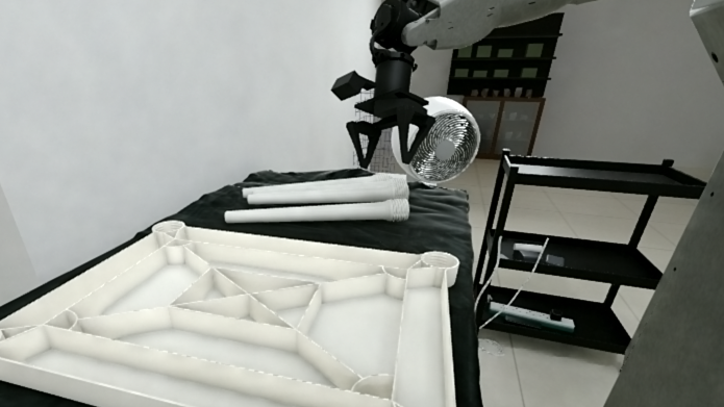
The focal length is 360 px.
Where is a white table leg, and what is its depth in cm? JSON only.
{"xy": [330, 197], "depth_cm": 94.2}
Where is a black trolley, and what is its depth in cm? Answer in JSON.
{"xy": [598, 325], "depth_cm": 153.8}
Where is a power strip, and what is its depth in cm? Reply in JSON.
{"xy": [535, 319], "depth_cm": 152.8}
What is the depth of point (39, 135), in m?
0.564
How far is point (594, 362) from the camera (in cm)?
147.9
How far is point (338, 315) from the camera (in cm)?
51.9
